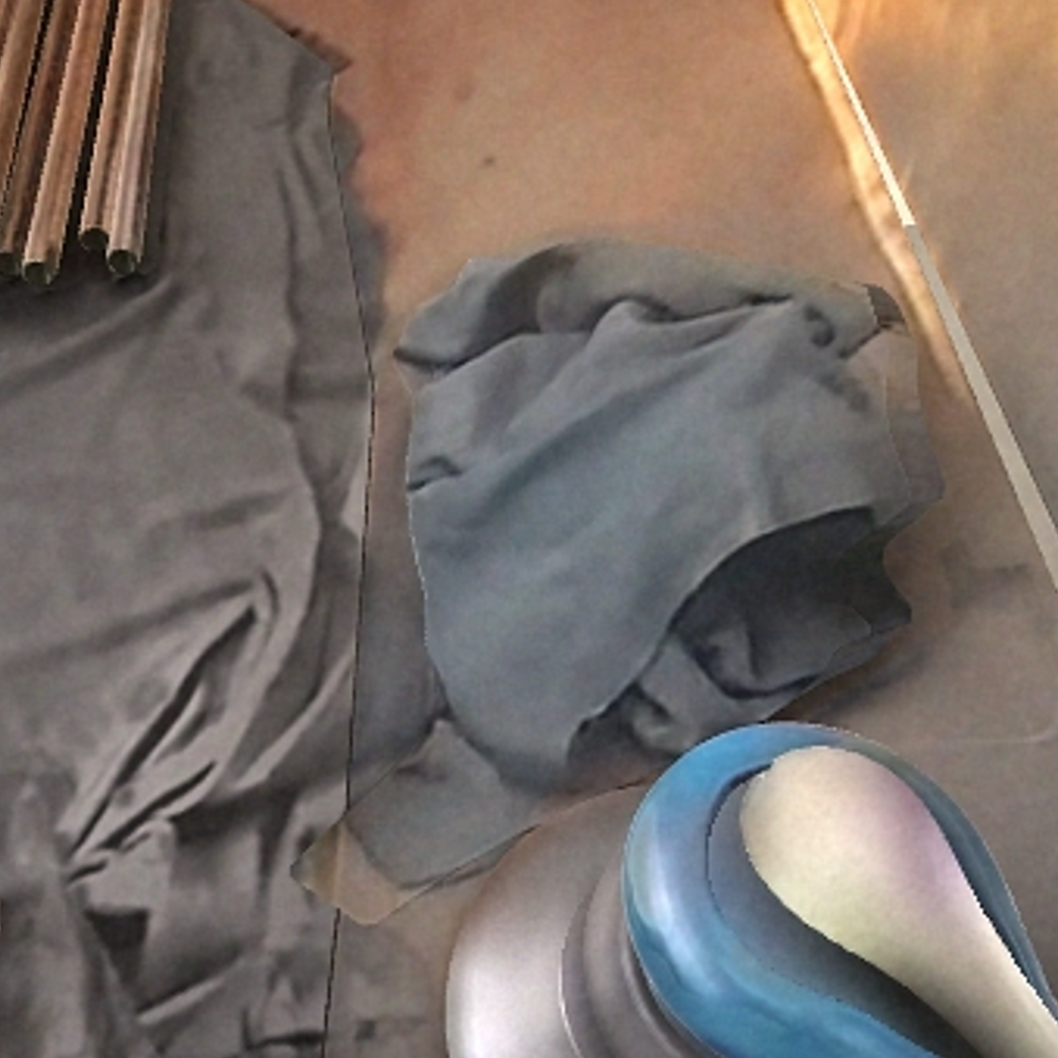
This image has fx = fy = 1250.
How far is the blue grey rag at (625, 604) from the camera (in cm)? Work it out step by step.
True span ≈ 13.5 cm
Edges: (418, 563), (876, 654)
Span in pixels = √((876 − 418)² + (654 − 563)²) = 467 px
Depth = focal length × true span ÷ span in pixels = 1250 × 13.5 ÷ 467 = 36.1 cm
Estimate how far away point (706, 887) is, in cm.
23.5
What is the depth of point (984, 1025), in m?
0.21
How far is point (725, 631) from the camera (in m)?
0.34
